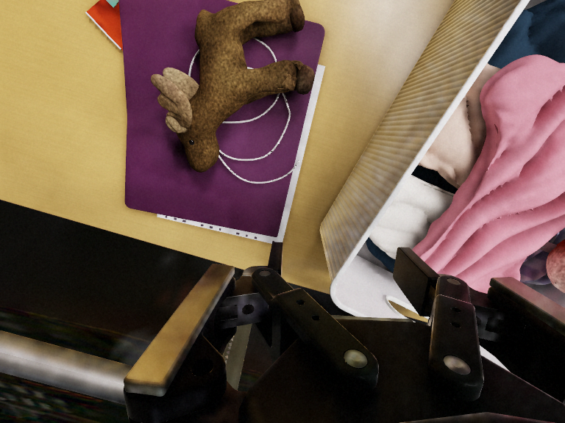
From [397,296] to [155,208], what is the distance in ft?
1.218

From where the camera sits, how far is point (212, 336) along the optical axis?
3.70 inches

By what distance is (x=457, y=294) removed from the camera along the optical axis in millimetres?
105

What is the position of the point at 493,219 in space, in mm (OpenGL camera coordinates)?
(220, -8, -273)

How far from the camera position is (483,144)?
278 millimetres

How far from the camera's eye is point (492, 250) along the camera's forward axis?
287 millimetres

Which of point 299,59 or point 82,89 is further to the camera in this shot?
point 82,89

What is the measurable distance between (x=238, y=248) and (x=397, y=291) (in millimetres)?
245

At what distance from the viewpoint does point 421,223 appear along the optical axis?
315 mm

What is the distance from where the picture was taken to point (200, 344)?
7.7cm

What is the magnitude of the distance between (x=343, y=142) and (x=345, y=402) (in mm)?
343

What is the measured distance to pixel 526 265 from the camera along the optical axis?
1.069ft

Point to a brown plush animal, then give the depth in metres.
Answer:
(217, 98), 0.298 metres

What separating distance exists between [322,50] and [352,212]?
0.212 meters

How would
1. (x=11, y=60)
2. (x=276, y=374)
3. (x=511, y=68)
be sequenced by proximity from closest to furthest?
(x=276, y=374)
(x=511, y=68)
(x=11, y=60)

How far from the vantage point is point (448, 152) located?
275mm

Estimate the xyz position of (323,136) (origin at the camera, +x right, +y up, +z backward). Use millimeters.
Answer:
(57, 105, -366)

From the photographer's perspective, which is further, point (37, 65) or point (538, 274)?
point (37, 65)
